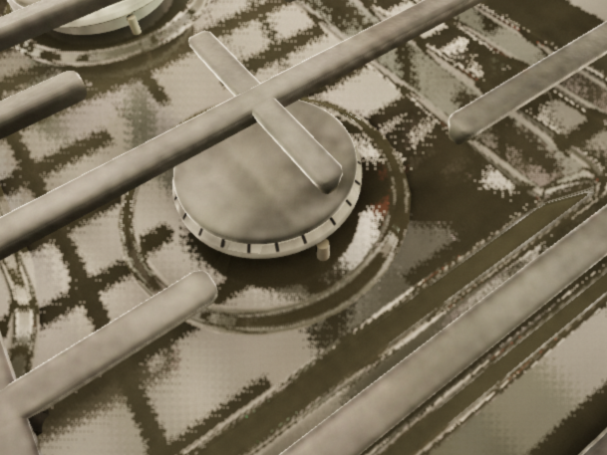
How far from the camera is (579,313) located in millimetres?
139

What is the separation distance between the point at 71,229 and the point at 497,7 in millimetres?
228

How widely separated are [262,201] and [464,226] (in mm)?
87

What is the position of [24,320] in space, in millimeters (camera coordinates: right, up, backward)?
(-112, -37, -177)

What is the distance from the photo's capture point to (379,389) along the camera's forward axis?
0.329 feet

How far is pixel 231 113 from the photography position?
0.488ft

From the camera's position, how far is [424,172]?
0.206m

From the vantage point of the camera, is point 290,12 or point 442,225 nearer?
point 442,225

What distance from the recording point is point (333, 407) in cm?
13.7

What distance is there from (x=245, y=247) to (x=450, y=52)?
143mm

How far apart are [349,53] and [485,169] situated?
0.287ft

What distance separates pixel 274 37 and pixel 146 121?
0.092 meters

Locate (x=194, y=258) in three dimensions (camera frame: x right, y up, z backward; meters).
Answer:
(-0.045, -0.013, -0.185)

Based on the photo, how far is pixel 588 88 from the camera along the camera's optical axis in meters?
0.194

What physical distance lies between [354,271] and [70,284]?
120mm

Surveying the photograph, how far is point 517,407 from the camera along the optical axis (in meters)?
0.124

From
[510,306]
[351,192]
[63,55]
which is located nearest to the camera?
[510,306]

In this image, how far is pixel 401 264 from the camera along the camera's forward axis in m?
0.182

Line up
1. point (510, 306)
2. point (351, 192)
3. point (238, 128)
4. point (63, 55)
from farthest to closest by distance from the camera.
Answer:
point (63, 55), point (351, 192), point (238, 128), point (510, 306)

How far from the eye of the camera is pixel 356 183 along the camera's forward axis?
179 millimetres

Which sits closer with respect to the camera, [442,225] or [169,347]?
[169,347]

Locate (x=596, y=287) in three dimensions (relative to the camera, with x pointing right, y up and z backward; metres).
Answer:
(0.097, -0.020, -0.148)

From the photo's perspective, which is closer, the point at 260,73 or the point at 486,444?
the point at 486,444
